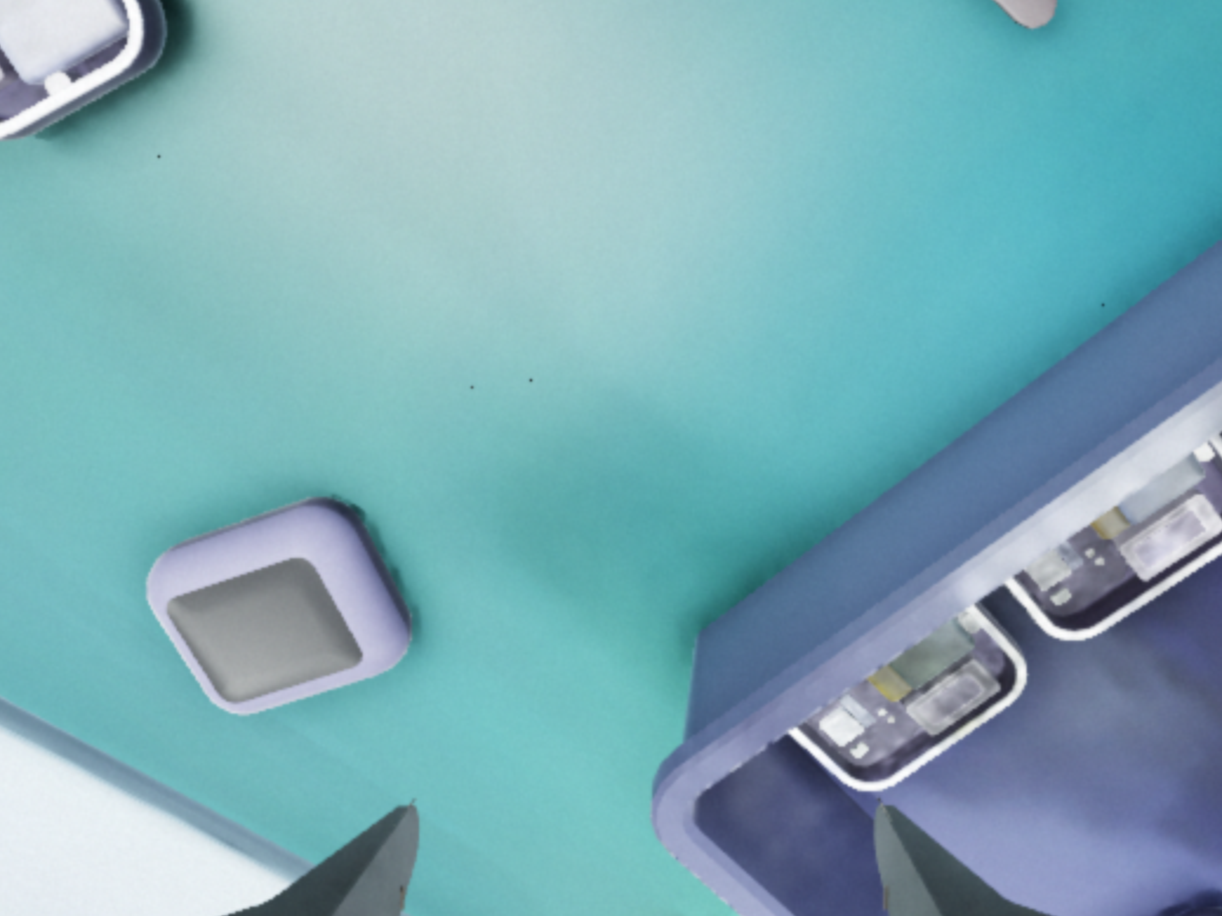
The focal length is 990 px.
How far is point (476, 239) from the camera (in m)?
0.174
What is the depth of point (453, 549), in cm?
19.9
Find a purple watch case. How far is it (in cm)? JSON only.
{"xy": [283, 575], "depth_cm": 18.4}
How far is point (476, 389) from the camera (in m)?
0.185
